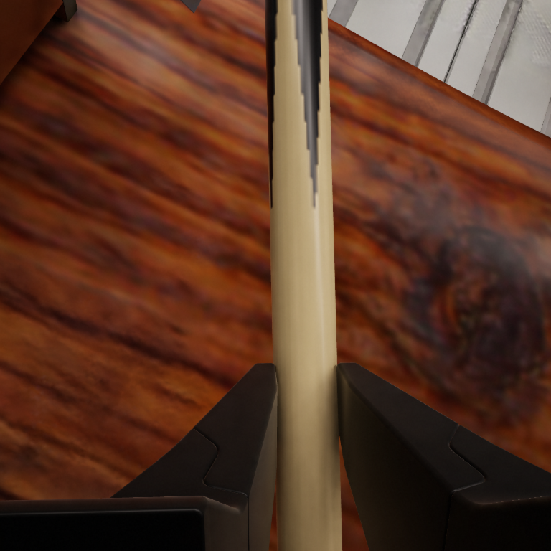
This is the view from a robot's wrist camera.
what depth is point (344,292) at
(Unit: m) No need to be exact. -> 0.21 metres
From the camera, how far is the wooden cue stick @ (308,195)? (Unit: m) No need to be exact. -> 0.11 metres
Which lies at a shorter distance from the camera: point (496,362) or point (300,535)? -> point (300,535)
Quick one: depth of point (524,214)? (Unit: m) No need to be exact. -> 0.24 metres
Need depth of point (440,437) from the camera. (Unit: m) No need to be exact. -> 0.07 metres
